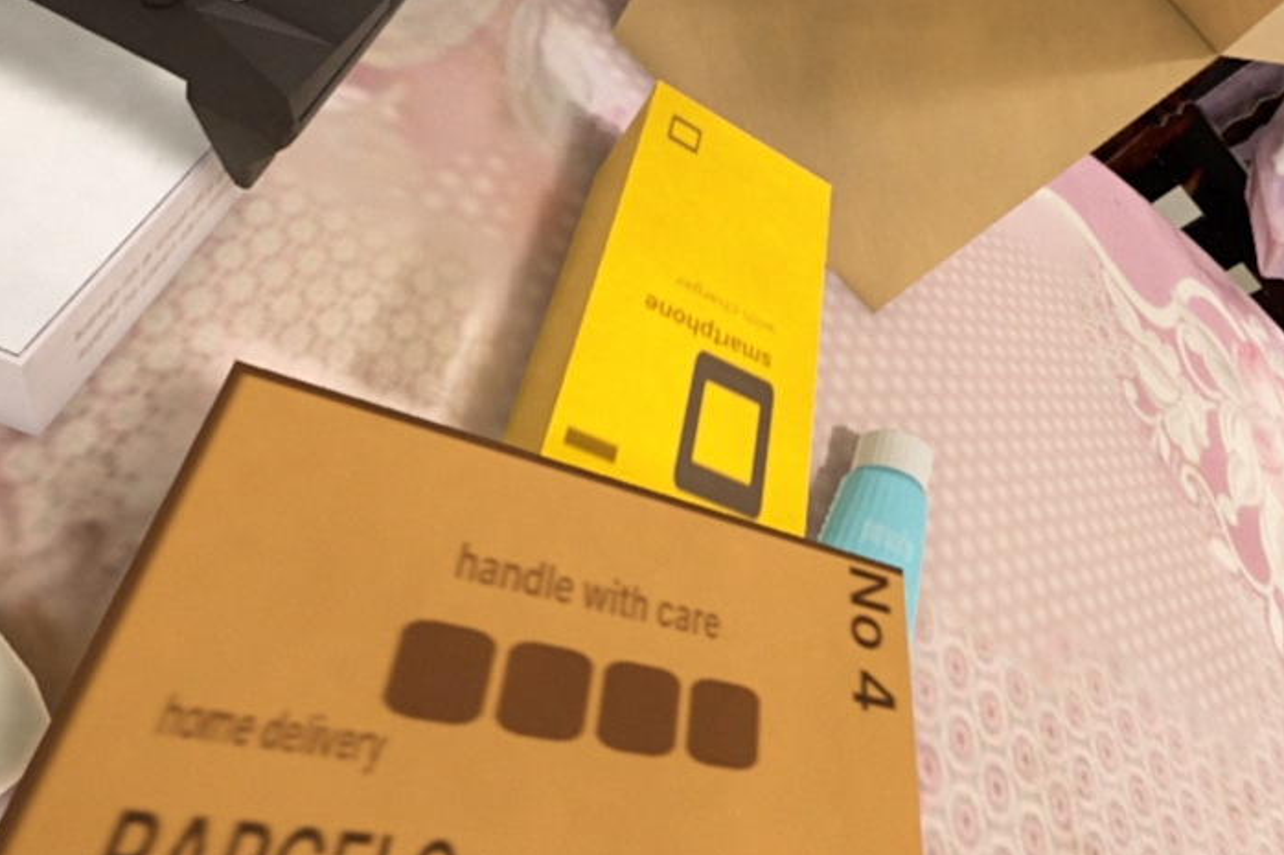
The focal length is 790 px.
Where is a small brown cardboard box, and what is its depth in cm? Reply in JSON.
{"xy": [308, 569], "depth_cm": 13.1}
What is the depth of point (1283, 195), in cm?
64.9
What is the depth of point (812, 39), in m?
0.352
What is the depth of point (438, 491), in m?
0.149
